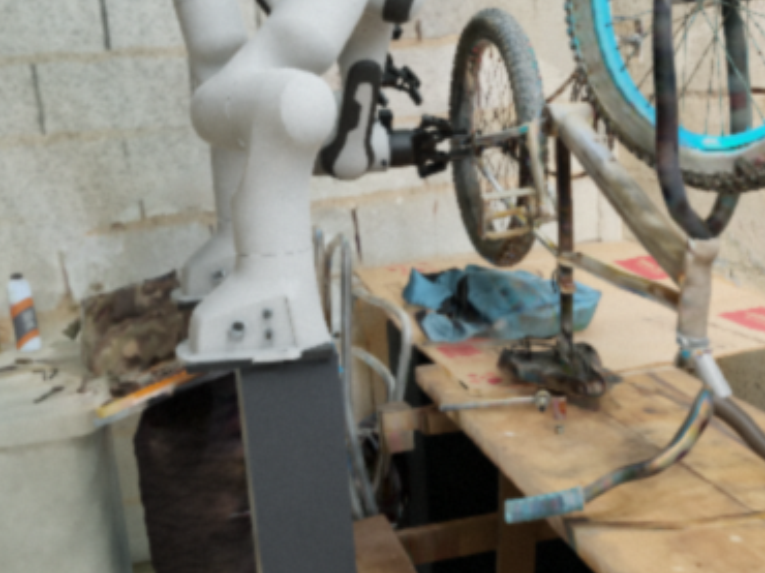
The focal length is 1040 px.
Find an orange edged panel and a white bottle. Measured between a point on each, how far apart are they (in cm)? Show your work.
Orange edged panel: at (106, 412), depth ≈ 200.6 cm
White bottle: at (32, 329), depth ≈ 262.8 cm
Offset across the image ≈ 42.0 cm
Depth offset = 262.8 - 200.6 = 62.2 cm
Straight-line distance = √(offset across the image² + depth offset²) = √(42.0² + 62.2²) = 75.1 cm
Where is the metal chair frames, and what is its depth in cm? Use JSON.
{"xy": [398, 391], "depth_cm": 220.4}
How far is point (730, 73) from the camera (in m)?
1.32
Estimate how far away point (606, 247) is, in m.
3.04
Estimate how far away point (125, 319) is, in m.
2.30
